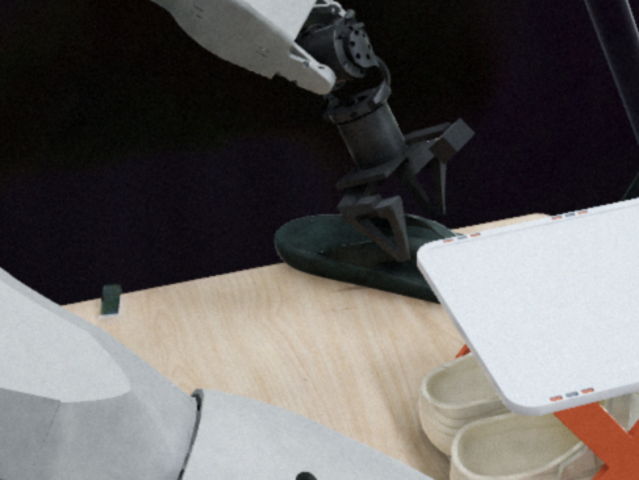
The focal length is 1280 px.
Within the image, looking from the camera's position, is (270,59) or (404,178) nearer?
(270,59)

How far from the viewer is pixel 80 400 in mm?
503

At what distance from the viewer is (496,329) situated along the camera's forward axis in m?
1.05

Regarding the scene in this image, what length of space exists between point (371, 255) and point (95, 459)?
0.88 m

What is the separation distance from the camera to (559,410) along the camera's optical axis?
970mm

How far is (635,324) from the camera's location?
1.04m

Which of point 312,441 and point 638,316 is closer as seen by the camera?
point 312,441

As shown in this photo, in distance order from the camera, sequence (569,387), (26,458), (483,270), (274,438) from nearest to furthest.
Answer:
(26,458) → (274,438) → (569,387) → (483,270)

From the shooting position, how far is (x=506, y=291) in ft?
3.57

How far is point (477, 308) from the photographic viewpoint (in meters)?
1.07

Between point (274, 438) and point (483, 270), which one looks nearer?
point (274, 438)

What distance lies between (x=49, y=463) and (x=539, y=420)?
0.69 metres

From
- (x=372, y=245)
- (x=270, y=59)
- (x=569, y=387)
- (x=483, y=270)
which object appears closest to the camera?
(x=569, y=387)

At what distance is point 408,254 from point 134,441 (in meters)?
0.83

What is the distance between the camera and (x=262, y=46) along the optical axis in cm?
126.2

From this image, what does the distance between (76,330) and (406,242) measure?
81.7 centimetres

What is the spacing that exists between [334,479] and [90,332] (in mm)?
120

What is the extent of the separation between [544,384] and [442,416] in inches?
6.72

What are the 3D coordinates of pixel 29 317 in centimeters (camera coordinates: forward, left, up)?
(51.7, 11.6, -3.1)

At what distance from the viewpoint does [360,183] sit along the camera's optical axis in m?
1.30

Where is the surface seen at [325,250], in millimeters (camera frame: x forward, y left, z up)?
(1404, -7, -12)

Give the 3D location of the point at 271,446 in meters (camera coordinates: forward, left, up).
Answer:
(0.539, 0.020, -0.087)

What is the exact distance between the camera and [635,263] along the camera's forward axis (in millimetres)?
1111
